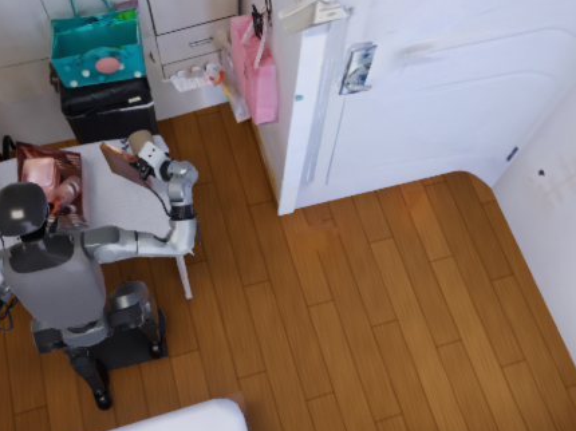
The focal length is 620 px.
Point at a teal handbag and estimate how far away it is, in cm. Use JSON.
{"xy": [121, 55], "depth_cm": 220.2}
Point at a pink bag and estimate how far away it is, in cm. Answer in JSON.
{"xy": [264, 107], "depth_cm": 232.7}
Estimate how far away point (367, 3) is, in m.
1.728
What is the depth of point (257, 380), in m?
2.502
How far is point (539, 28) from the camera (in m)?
2.120
